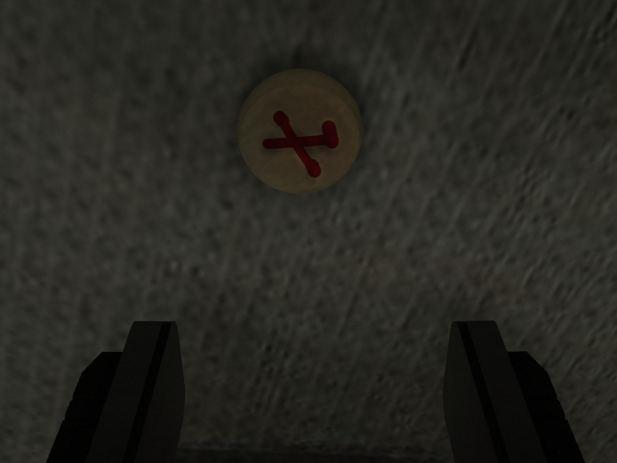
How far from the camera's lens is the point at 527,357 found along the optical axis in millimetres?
122

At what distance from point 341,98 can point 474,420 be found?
6.5 centimetres

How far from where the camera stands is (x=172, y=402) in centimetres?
12.4

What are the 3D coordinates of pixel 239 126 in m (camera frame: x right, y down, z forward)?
(-0.014, -0.021, 0.146)

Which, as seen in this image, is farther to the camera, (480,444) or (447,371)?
(447,371)

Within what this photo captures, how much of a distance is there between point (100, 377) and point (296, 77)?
66 mm

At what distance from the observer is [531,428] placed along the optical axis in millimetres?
104

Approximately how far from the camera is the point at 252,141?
14.6cm

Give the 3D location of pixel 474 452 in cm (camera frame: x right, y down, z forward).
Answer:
(2.5, 3.4, 11.2)

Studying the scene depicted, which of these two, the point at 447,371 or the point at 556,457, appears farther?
the point at 447,371

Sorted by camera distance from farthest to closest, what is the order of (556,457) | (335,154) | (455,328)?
(335,154), (455,328), (556,457)

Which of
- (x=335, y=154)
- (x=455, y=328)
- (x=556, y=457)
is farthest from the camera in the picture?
(x=335, y=154)

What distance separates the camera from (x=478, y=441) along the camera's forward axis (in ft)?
0.358

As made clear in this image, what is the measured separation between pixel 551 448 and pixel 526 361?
1.8cm

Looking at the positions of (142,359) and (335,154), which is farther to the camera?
(335,154)

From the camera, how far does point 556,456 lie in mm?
104

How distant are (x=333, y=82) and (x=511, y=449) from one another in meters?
0.077

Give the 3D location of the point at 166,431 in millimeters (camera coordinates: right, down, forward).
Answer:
(-23, 32, 120)

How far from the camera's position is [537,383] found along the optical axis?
11.7cm

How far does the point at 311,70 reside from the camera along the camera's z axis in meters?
0.145

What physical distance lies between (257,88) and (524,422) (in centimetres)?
8.0

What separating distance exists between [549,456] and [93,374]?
71 mm

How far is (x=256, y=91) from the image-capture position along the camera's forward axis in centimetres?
14.4
